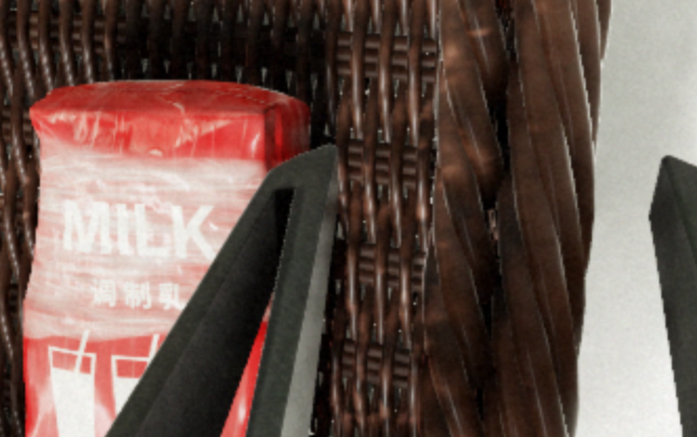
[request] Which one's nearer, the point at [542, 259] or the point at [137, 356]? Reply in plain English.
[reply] It's the point at [542, 259].
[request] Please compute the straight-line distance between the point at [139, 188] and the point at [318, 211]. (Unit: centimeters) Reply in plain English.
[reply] The distance is about 8.2 cm.
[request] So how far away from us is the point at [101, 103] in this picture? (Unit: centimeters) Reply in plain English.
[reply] Roughly 18.7 cm.
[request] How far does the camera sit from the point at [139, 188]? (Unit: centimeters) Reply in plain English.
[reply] 18.4 cm or so.
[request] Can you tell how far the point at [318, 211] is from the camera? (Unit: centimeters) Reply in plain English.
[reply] The point at [318, 211] sits about 10.9 cm away.
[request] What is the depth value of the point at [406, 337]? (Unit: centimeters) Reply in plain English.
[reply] 20.8 cm or so.
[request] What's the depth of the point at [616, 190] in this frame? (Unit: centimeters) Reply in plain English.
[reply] Roughly 19.5 cm.
